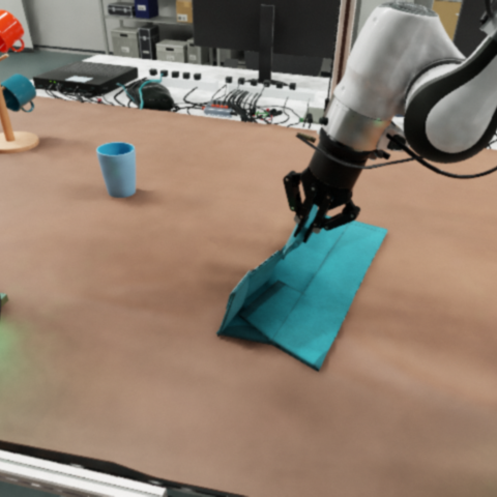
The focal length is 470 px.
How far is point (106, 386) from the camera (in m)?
0.61
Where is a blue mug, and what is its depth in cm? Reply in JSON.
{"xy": [25, 90], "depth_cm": 121.3}
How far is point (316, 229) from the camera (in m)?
0.74
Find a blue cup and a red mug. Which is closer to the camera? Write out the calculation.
Blue cup: at (119, 169), depth: about 99.4 cm
Red mug: at (7, 26), depth: about 112.0 cm
Depths: 99.4 < 112.0
Answer: blue cup
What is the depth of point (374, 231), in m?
0.96
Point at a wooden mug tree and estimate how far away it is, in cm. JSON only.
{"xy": [11, 143], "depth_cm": 122.5}
